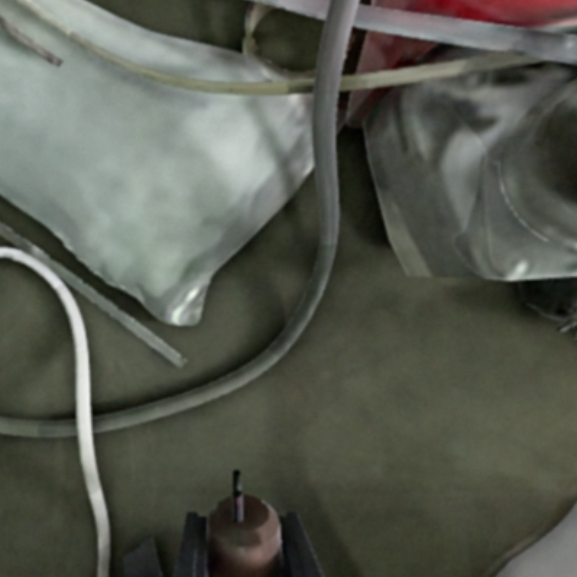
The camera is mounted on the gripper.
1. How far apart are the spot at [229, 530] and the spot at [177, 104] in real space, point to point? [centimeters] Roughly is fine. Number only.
15
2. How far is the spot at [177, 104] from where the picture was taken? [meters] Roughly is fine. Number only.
0.13
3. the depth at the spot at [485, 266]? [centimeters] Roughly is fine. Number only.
11
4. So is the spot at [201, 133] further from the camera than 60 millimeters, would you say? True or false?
true
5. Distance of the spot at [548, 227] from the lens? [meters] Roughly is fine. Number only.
0.11
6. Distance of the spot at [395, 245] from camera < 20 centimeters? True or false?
true
